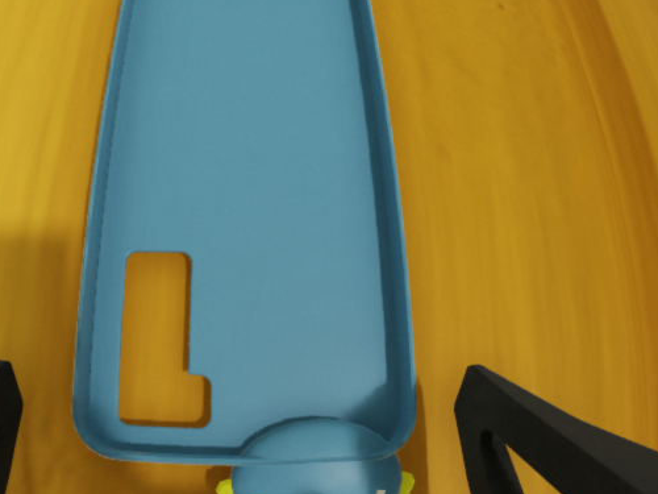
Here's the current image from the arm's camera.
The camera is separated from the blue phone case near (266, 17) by 15.6 cm.
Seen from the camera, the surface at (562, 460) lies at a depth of 7.7 cm.
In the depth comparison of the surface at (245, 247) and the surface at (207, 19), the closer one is the surface at (245, 247).
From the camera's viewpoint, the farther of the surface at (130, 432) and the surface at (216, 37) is the surface at (216, 37).
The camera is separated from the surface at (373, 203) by 14.1 cm.
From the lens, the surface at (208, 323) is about 12.5 cm away.
